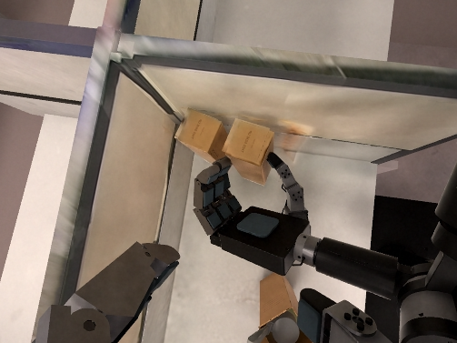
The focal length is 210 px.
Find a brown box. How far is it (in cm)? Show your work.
Location: (239, 146)
Edges: (225, 141), (266, 157)
Span in the image = √((266 - 225)² + (157 - 141)²) = 44 px
Actual span ≈ 7.4 cm
Distance = focal length × actual span / span in the image = 210 × 7.4 / 44 = 35.3 cm
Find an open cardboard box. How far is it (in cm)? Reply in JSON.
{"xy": [279, 302], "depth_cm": 38.7}
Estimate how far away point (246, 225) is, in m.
0.360
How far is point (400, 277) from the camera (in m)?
0.246
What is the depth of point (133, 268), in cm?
10.6
